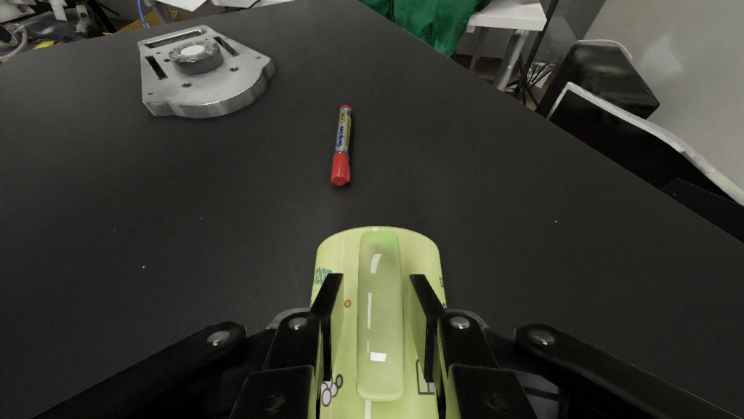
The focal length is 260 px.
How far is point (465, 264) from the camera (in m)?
0.23
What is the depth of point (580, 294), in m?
0.21
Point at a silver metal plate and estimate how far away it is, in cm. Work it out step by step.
Location: (174, 92)
Opposite edges: (141, 78), (273, 63)
Size in the image = sqrt((273 - 141)^2 + (78 - 63)^2) = 133 px
True size: about 19.2 cm
Distance from the camera = focal length * true size / size in the image = 260 * 19.2 / 133 = 37.5 cm
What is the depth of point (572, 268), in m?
0.22
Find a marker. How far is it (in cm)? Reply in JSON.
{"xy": [344, 124], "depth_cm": 31.5}
